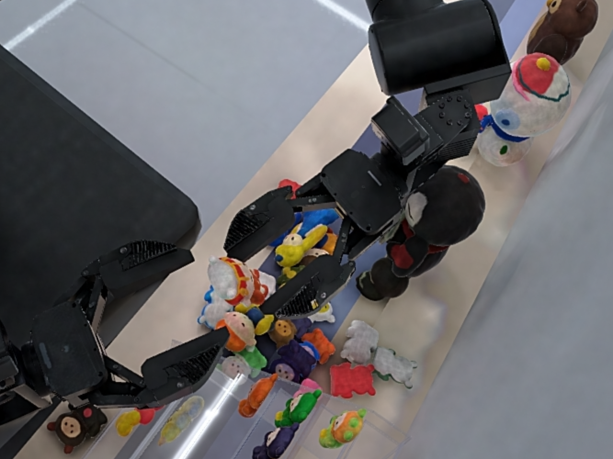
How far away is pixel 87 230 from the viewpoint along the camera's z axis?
1.187 m

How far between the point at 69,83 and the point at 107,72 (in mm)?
87

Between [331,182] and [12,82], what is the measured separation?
731mm

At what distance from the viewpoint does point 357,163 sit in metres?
0.788

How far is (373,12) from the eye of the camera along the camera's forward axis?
85.0 centimetres

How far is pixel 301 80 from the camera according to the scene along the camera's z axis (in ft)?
6.034

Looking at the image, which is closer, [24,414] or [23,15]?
[24,414]

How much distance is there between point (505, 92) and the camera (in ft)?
3.698

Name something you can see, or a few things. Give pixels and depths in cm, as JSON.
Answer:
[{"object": "yellow haired figurine", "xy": [322, 218], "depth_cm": 104.9}, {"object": "dark brown statue", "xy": [581, 13], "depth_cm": 128.8}, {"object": "dark brown bear figurine", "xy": [87, 417], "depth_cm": 85.1}]

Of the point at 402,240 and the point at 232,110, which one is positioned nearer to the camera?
the point at 402,240

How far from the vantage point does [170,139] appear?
163.9 centimetres

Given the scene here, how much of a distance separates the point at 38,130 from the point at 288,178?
42.4cm

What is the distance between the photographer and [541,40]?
4.384ft

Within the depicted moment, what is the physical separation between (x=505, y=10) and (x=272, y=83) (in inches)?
21.56

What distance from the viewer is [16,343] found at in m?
1.067

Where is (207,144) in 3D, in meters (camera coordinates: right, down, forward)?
(-0.202, -0.173, 1.661)

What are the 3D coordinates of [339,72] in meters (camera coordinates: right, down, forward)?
(0.076, -0.363, 1.890)

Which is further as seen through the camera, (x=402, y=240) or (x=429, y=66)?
(x=402, y=240)
